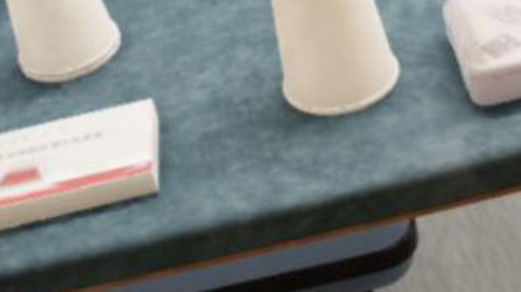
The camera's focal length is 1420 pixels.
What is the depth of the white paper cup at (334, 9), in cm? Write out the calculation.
Real span ~ 6.2 cm
Opposite edges: (275, 18), (374, 3)
Span in pixels = sqrt((374 - 275)**2 + (18 - 3)**2) = 100 px
Distance from the camera = focal length * real span / span in pixels = 1420 * 6.2 / 100 = 88.0 cm
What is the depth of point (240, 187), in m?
0.84
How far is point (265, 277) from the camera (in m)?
1.60
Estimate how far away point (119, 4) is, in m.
1.07
